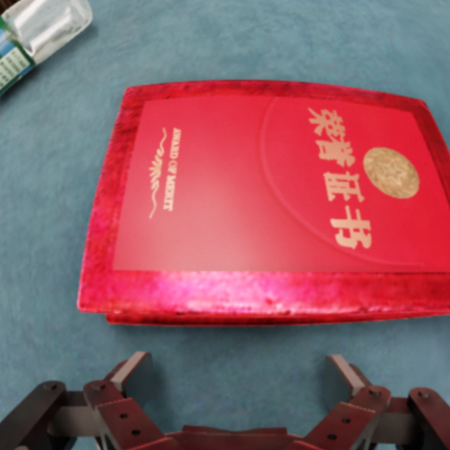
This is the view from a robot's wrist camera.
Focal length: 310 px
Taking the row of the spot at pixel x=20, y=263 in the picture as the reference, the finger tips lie below it.
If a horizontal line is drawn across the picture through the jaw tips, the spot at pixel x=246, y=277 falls above it.
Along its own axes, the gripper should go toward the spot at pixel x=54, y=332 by 4.4 inches left and 0.4 inches up.
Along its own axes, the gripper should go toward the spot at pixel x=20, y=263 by 5.7 inches left and 2.0 inches up.
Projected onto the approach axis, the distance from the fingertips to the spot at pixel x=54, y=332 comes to 0.4 inches.
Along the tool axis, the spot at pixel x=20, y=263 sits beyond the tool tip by 0.8 inches.
